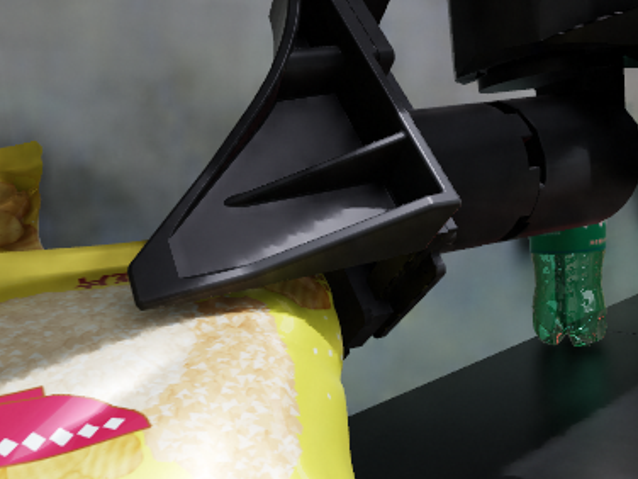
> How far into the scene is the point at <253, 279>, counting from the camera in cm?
13.5
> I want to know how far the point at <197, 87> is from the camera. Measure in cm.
34.5
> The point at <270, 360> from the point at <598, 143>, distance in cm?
17.1
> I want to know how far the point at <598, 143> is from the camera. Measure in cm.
23.7
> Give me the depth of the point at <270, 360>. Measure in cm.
12.2
